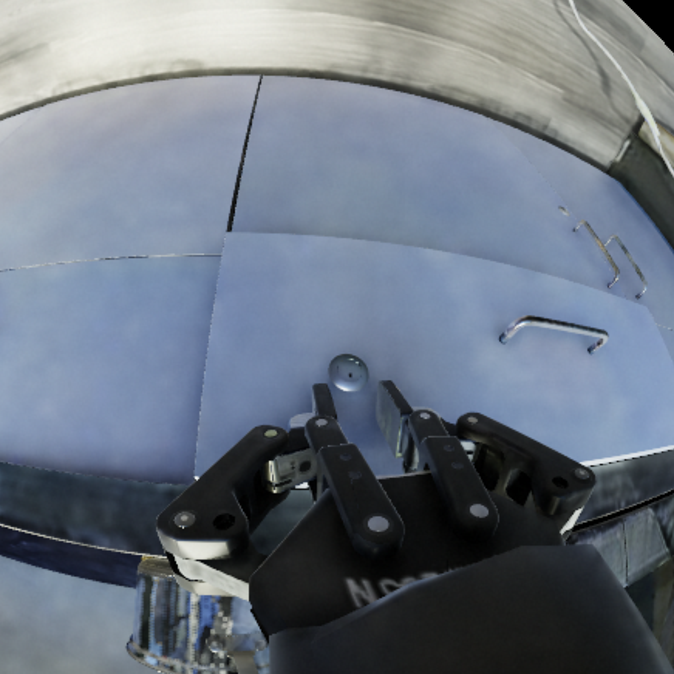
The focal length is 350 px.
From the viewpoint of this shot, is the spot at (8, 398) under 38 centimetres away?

yes

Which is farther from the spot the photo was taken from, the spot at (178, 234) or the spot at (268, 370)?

It's the spot at (178, 234).

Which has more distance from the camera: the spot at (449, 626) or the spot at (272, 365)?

That's the spot at (272, 365).

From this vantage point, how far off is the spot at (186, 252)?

Depth: 25.2 centimetres.

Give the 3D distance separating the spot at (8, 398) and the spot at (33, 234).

My estimate is 18.4 centimetres.

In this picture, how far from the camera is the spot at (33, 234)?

24.4 centimetres, roughly.

